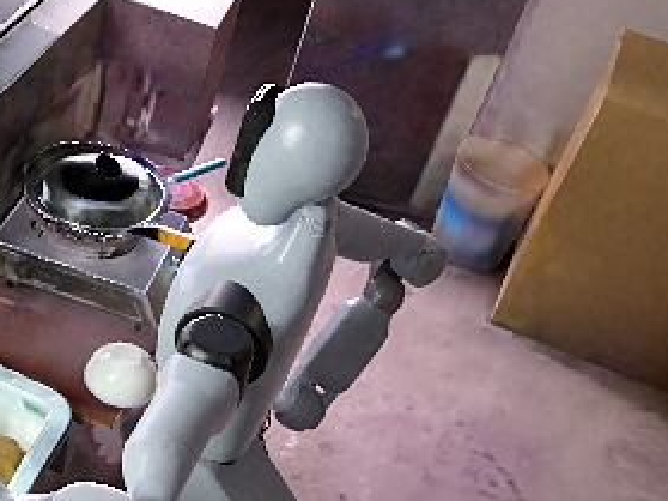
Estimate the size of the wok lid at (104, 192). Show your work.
True size ≈ 26.3 cm
Edge pixels: (33, 192), (165, 192)
Size in the image = 165 - 33 = 132 px
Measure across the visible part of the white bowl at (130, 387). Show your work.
True size ≈ 12.3 cm
Edge pixels: (120, 342), (120, 407)
Size in the image = 407 - 342 = 65 px
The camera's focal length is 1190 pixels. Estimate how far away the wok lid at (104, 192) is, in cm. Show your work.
Depth = focal length · true size / size in the image = 1190 · 26.3 / 132 = 237.1 cm
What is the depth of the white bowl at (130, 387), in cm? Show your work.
Depth = focal length · true size / size in the image = 1190 · 12.3 / 65 = 225.2 cm
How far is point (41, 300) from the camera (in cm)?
242.6
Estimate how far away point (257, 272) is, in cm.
165.0
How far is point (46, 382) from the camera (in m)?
2.26
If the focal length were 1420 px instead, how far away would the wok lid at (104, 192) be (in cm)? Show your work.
Depth = focal length · true size / size in the image = 1420 · 26.3 / 132 = 282.9 cm
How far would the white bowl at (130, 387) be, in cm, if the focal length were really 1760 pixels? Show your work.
Depth = focal length · true size / size in the image = 1760 · 12.3 / 65 = 333.0 cm
